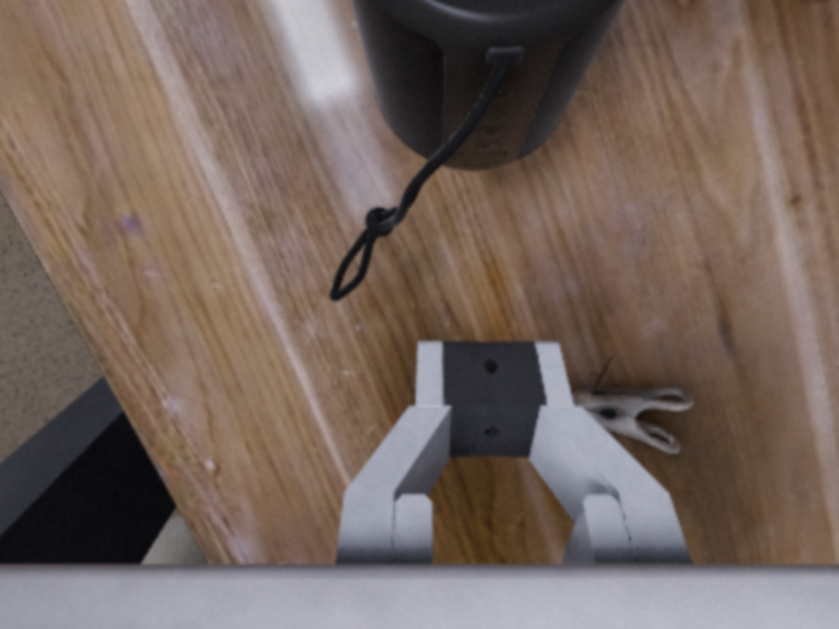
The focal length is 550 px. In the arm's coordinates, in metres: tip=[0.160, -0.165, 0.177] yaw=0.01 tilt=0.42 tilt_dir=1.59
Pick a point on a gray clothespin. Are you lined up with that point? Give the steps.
Gray clothespin: pixel (624, 410)
Going straight down, the gripper lands at: (453, 200)
Gap right in the image ≈ 0.098 m
Gap up in the image ≈ -0.118 m
Image right, in the arm's axes = (cos(yaw), sin(yaw)) = (cos(0.01), sin(0.01)) = (1.000, 0.010)
Image up, in the arm's axes = (-sin(yaw), cos(yaw)) = (-0.010, 1.000)
Move = gap right · image right + gap up · image up = 0.098 · (1.000, 0.010) + (-0.118) · (-0.010, 1.000) = (0.099, -0.117) m
Target = tip + move = (0.160, -0.165) + (0.099, -0.117) = (0.259, -0.282) m
Length of the move = √(0.099² + (-0.117)²) = 0.153 m
Lined up (within 0.02 m)? 0.153 ≥ 0.02, so no
